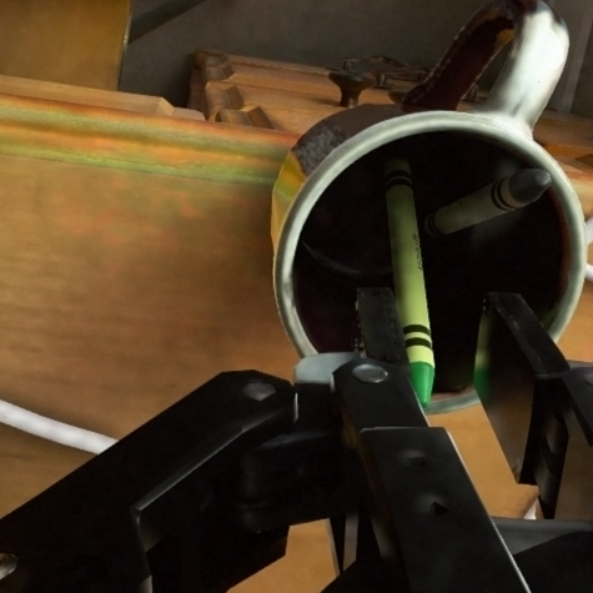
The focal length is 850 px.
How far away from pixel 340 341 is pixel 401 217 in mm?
42

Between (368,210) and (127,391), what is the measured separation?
0.10 metres

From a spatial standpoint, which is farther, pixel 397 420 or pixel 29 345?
pixel 29 345

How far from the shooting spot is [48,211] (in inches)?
10.63

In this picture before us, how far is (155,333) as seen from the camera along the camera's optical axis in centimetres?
28.8

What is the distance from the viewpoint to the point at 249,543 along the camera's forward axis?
0.12m

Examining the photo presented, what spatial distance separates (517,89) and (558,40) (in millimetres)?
14

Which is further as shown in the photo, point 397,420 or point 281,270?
point 281,270

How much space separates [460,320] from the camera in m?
0.24

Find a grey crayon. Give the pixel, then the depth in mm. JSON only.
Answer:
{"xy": [460, 212], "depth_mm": 235}

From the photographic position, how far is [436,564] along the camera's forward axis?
3.14 inches

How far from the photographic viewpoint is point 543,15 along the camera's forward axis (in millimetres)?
191

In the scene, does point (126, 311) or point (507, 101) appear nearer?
point (507, 101)

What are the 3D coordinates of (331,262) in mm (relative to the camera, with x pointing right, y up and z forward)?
(11, 11, 277)

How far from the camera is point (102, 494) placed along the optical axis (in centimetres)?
9.5

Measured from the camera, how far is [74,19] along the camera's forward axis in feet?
1.88

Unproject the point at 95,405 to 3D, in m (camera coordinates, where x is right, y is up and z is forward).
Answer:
(-0.070, -0.038, 0.294)

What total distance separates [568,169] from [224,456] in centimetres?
29.5
